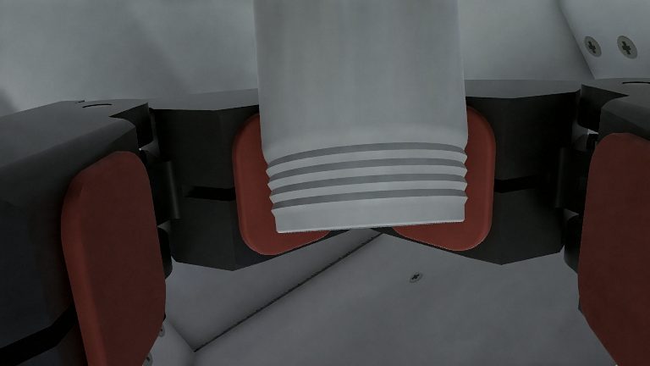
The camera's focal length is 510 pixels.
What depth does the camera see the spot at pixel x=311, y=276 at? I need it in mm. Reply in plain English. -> It's 338 mm away.
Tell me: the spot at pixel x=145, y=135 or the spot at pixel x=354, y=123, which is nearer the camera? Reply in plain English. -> Should be the spot at pixel x=354, y=123.
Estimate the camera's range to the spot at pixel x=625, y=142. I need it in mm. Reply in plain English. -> About 73 mm.
